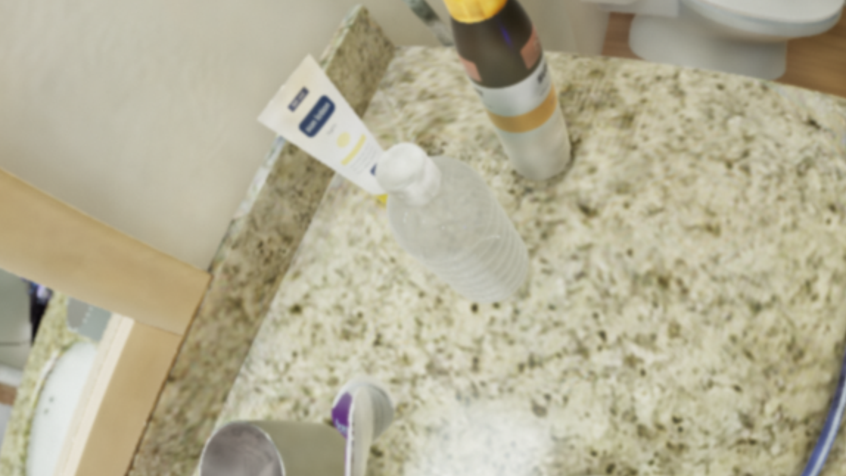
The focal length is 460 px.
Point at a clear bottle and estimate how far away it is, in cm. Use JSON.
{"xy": [465, 212], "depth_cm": 23.5}
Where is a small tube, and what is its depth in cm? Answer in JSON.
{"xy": [375, 413], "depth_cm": 18.1}
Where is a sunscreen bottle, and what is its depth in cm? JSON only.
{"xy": [526, 106], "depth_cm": 27.5}
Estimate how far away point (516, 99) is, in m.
0.269
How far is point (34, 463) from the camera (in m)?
0.290
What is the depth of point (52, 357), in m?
0.300
